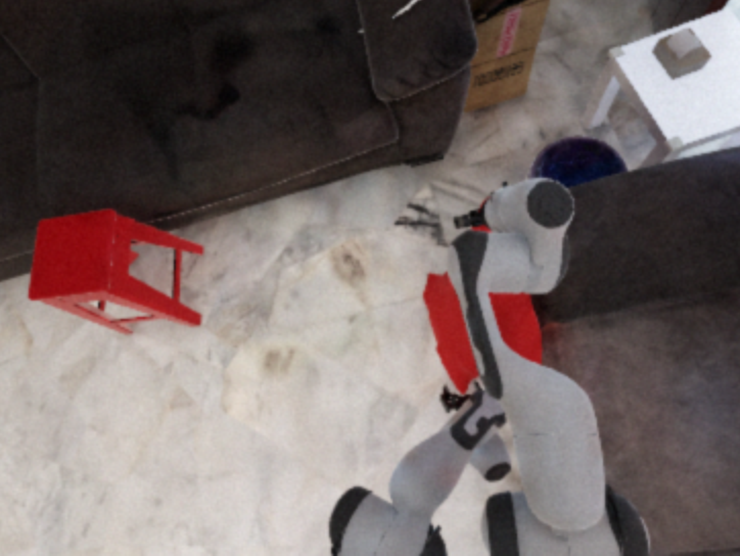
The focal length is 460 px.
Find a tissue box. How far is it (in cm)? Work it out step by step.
Pixel: (679, 48)
Edges: (668, 34), (694, 71)
Span in pixels = √((694 - 668)² + (71 - 34)²) = 45 px
Real span ≈ 12.2 cm
Depth = focal length · real span / span in pixels = 460 · 12.2 / 45 = 124.7 cm
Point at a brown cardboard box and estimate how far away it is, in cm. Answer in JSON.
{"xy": [497, 82], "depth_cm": 159.0}
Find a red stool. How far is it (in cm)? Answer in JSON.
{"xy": [80, 250], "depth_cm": 129.8}
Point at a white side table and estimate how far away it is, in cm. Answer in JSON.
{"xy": [712, 105], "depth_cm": 121.6}
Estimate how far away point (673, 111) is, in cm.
123.0
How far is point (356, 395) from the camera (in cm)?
149.9
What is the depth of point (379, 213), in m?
1.669
